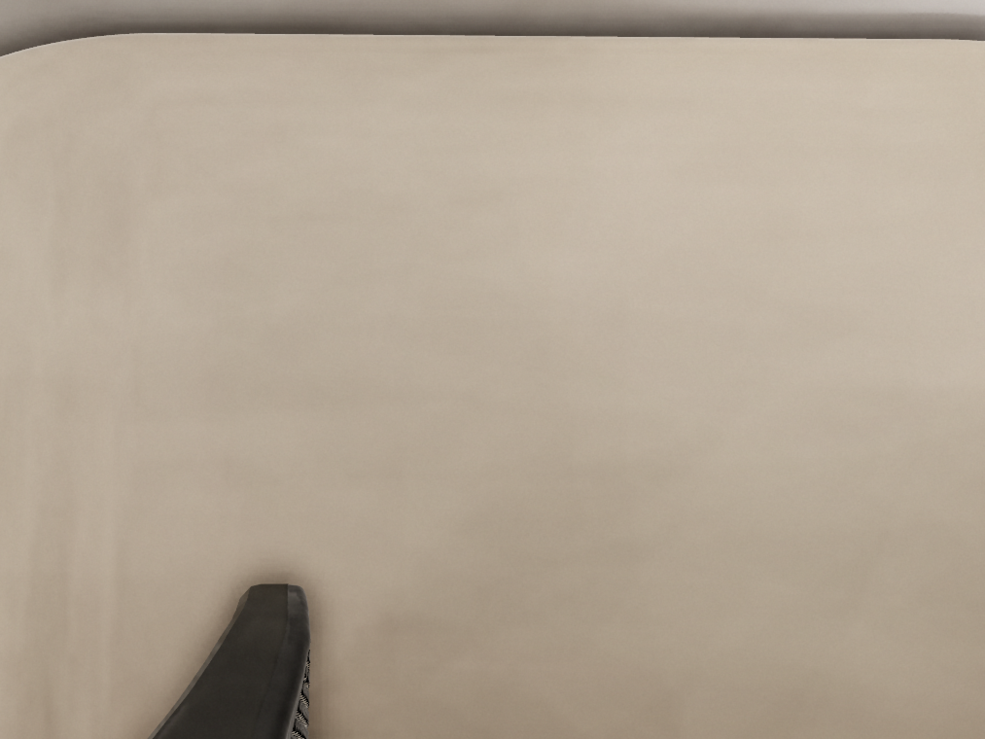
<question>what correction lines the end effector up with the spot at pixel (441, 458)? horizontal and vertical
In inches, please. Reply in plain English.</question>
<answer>Shift it 1.4 inches left and 0.5 inches up.</answer>
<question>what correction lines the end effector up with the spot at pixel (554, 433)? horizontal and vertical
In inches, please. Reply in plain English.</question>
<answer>Shift it 0.8 inches left and 0.6 inches up.</answer>
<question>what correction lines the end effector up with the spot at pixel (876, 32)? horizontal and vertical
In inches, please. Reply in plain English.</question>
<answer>Shift it 1.4 inches right and 2.3 inches up.</answer>
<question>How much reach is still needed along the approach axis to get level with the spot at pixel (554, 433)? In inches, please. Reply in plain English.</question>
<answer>Still 1.1 inches.</answer>
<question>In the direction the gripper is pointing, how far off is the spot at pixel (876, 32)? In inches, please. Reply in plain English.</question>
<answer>Around 3.2 inches to go.</answer>
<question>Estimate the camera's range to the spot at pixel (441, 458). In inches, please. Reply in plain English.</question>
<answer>I'd estimate 5.4 inches.</answer>
